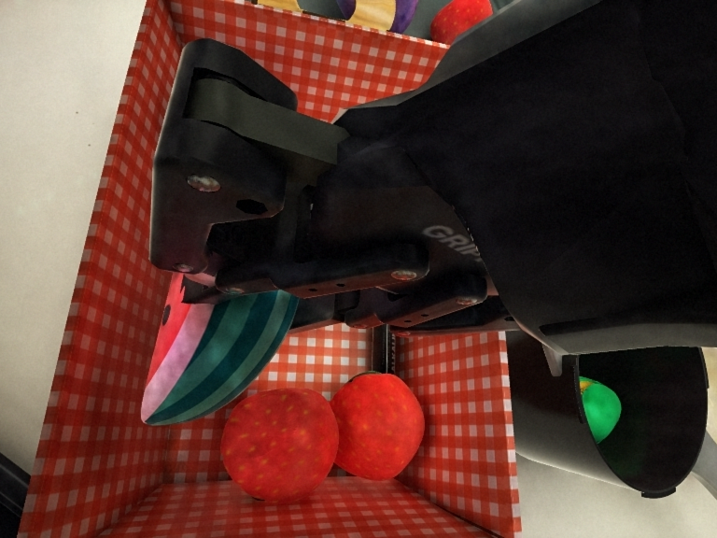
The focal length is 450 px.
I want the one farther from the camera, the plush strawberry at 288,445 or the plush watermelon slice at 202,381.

The plush strawberry

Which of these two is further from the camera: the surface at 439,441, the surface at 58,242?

The surface at 58,242

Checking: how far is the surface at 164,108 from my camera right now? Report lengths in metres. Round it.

0.24 metres

